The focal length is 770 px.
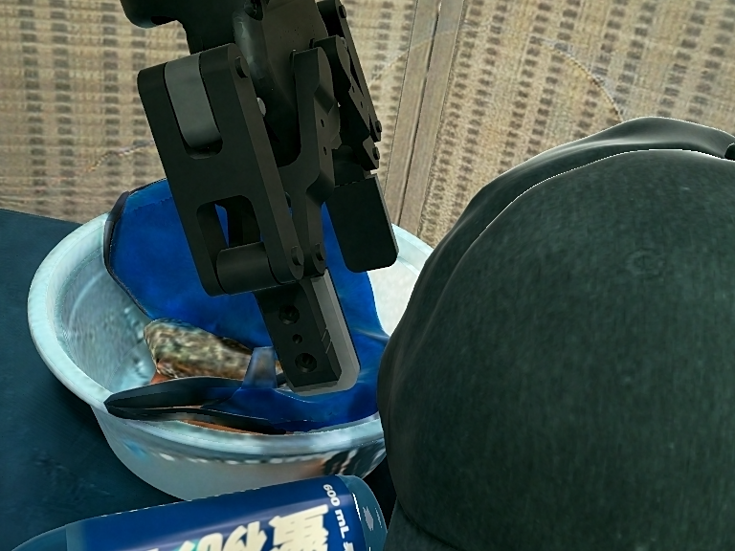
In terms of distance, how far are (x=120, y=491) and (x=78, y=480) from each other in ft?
0.08

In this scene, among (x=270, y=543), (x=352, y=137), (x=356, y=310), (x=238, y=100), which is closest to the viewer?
(x=238, y=100)

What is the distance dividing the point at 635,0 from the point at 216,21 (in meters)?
0.59

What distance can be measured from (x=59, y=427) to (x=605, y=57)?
0.57 m

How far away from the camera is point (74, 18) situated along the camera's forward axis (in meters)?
0.66

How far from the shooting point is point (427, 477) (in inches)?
9.01

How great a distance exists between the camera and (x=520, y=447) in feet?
0.68

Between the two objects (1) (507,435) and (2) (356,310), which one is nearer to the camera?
(1) (507,435)

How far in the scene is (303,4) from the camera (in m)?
0.25

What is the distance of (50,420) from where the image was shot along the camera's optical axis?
47.1cm

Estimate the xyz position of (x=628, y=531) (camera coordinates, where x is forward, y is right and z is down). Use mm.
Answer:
(197, 66, 65)

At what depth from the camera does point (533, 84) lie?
0.77 meters

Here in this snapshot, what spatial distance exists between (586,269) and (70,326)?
32.7cm

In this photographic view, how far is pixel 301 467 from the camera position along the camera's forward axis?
396 mm

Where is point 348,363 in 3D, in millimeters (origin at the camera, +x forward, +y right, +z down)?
(229, -6, 26)

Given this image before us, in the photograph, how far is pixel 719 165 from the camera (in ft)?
0.78

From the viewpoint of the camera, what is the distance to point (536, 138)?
792mm

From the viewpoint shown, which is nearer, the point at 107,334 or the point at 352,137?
the point at 352,137

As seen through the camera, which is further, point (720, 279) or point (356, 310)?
point (356, 310)

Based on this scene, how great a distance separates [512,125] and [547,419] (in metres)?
0.63

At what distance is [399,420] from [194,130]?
0.382ft

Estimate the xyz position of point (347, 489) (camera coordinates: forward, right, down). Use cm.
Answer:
(37.3, -0.9, 10.3)

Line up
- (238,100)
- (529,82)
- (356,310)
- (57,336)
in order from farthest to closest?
(529,82) → (356,310) → (57,336) → (238,100)
